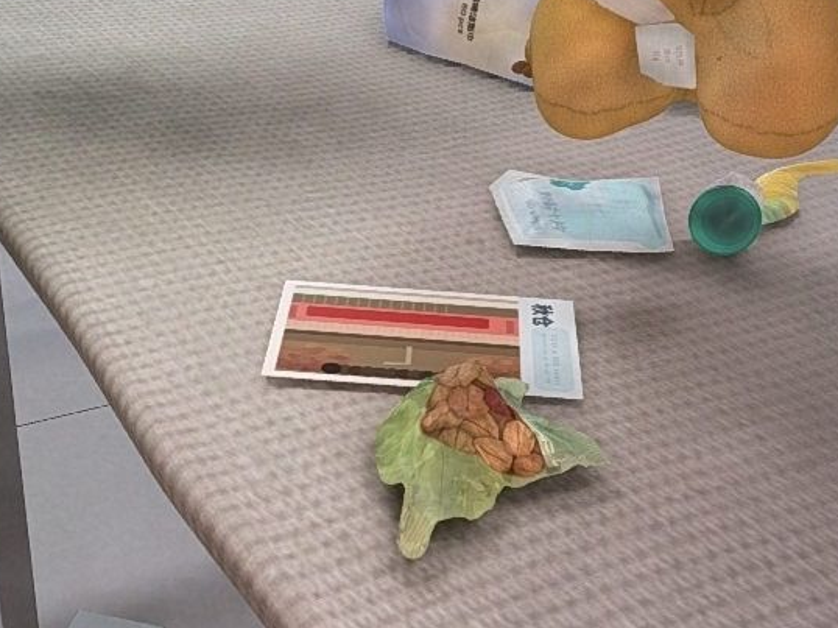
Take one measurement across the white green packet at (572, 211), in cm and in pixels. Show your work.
Actual span ≈ 9.0 cm
Endpoints: (498, 208), (664, 215)
Span in pixels = √((664 - 498)² + (215 - 208)²) = 166 px
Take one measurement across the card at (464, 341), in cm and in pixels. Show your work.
Actual span ≈ 14.0 cm
Endpoints: (272, 327), (577, 350)
Span in pixels = √((577 - 272)² + (350 - 327)²) = 306 px
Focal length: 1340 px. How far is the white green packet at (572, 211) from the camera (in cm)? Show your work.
Depth = focal length · actual span / span in pixels = 1340 · 9.0 / 166 = 72.7 cm
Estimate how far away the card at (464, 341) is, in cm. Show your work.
Depth = focal length · actual span / span in pixels = 1340 · 14.0 / 306 = 61.3 cm
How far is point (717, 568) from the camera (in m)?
0.485
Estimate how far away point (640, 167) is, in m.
0.807
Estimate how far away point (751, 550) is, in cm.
49.4
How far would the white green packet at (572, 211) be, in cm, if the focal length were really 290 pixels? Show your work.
Depth = focal length · actual span / span in pixels = 290 · 9.0 / 166 = 15.7 cm
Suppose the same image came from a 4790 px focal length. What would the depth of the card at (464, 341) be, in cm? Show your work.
Depth = focal length · actual span / span in pixels = 4790 · 14.0 / 306 = 219.2 cm
